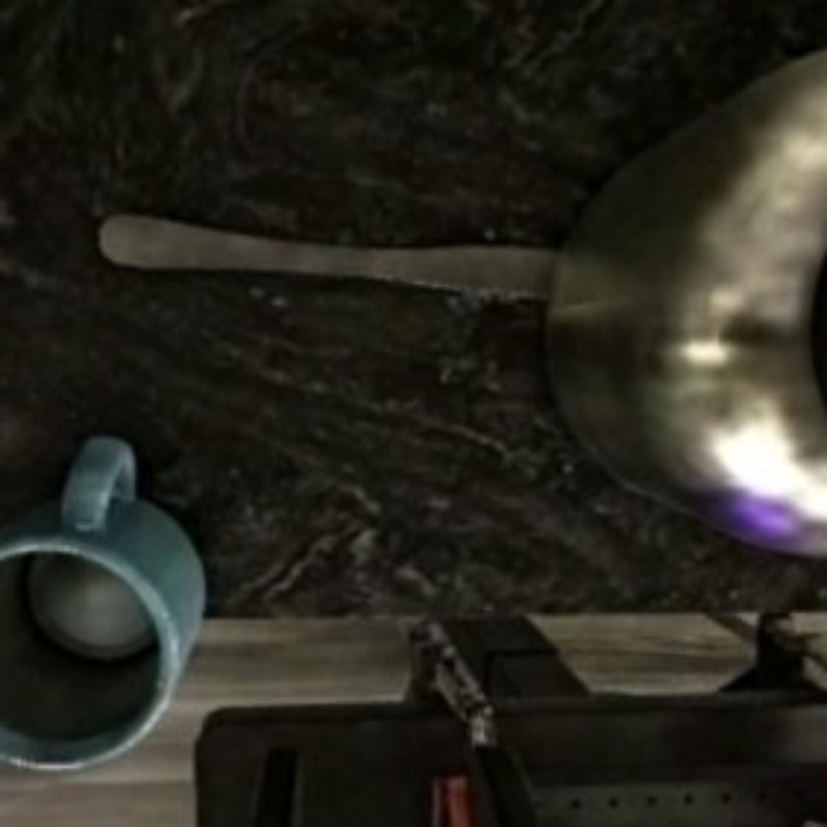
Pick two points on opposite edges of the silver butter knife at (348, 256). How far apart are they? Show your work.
Real span ≈ 18.5 cm
Edge pixels: (99, 237), (553, 273)
Span in the image = √((553 - 99)² + (273 - 237)²) = 455 px
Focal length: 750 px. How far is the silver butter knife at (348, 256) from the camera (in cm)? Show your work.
Distance = focal length · real span / span in the image = 750 · 18.5 / 455 = 30.5 cm
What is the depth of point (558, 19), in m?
0.29
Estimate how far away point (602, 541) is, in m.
0.34
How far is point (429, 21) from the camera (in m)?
0.29
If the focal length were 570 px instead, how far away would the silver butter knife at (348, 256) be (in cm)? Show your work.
Distance = focal length · real span / span in the image = 570 · 18.5 / 455 = 23.2 cm
